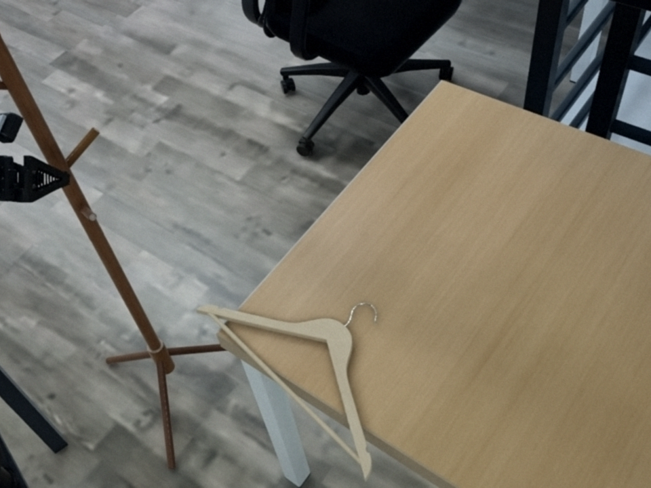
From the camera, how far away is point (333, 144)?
271.0cm

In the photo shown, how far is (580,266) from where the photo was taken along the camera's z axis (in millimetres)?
1397

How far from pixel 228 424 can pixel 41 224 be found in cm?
107.2

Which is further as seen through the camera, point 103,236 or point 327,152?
point 327,152

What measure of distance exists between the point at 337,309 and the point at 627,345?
49.8 centimetres

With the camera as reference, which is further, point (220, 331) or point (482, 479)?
point (220, 331)

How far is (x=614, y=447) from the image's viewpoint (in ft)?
3.899

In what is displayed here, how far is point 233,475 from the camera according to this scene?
78.37 inches

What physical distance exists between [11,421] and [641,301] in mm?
1725

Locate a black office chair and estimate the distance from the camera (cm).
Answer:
(385, 30), 232.5 cm

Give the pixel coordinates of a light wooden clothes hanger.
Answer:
(340,337)

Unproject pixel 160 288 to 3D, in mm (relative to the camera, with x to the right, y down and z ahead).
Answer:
(-531, 143, 2391)

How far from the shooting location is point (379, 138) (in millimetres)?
2704

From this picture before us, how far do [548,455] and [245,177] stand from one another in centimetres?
169.0

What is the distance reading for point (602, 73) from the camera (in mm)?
1702

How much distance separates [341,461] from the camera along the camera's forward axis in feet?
6.526

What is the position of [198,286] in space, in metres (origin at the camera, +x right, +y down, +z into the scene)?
(-0.406, 0.135, 2.381)

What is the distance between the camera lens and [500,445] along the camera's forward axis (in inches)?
47.47

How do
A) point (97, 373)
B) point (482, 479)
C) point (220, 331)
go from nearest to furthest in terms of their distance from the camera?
point (482, 479)
point (220, 331)
point (97, 373)
